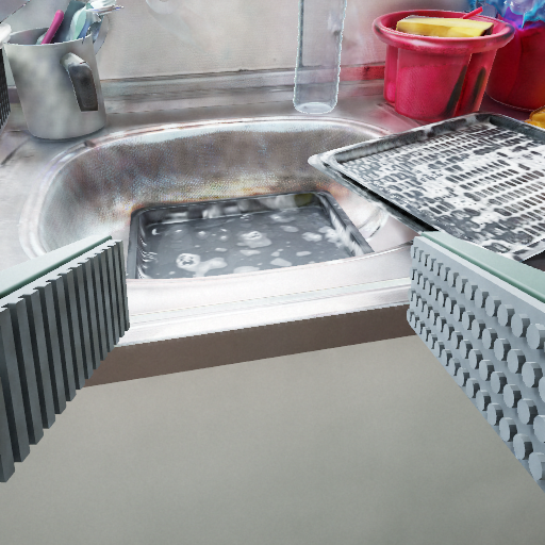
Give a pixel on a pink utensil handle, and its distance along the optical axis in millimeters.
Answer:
[53,26], 606 millimeters

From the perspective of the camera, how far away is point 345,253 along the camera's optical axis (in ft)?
1.906

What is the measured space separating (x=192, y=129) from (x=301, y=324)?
0.415 meters

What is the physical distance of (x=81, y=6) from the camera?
62.0 cm

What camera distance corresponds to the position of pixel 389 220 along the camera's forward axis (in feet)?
2.036

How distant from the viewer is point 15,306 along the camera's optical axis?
2.58 inches

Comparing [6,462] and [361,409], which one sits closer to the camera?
[6,462]

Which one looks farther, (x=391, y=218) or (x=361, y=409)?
(x=391, y=218)

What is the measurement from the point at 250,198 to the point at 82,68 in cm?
25.6

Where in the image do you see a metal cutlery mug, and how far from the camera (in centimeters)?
[67,82], 57.7 centimeters

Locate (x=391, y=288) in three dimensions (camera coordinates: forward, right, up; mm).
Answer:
(360, 88, -12)

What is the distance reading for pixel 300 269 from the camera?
39.9cm

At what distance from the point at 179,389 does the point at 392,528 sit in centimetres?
44.6

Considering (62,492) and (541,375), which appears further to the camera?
(62,492)

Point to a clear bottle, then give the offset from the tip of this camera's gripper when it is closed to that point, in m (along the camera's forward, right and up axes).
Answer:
(325, 49), offset (0.515, 0.070, 0.293)

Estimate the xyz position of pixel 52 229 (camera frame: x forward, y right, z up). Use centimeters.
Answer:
(50.2, -22.7, 4.5)

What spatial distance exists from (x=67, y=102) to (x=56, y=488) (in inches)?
17.05

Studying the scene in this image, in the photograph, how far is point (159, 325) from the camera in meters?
0.331

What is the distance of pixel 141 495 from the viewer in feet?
1.656

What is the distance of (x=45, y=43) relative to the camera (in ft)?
1.982
